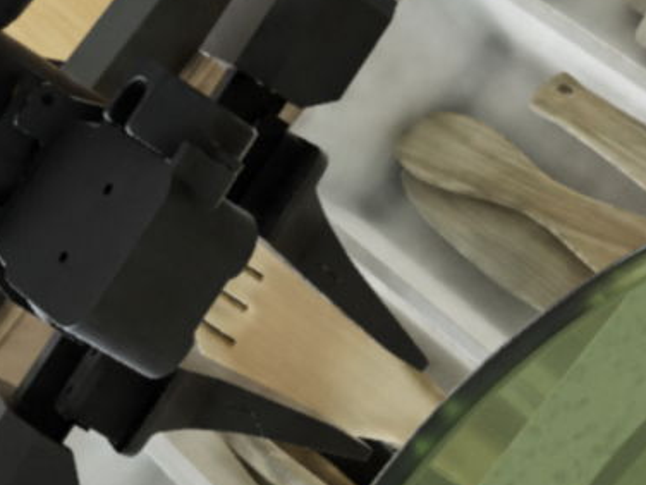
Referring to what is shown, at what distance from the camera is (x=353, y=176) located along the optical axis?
0.82m

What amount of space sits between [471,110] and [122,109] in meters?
0.24

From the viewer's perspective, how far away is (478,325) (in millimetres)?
758

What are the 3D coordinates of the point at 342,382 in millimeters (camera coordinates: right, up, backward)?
(6, -43, -757)

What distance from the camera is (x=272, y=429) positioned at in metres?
0.69

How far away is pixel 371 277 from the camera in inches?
30.60

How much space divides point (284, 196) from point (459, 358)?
0.429 feet

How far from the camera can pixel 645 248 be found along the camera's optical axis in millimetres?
270

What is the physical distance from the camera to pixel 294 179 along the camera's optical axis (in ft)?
2.17

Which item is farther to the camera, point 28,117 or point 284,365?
point 284,365

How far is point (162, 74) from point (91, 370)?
97 mm

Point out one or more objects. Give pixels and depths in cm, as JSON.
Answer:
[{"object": "wooden spoon", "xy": [614, 231], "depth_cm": 73.6}]

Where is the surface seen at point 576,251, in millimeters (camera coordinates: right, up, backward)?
(76, -3, -740)

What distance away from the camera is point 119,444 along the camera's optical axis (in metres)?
0.66

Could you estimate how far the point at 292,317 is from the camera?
0.78 m

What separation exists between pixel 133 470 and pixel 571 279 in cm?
17.7
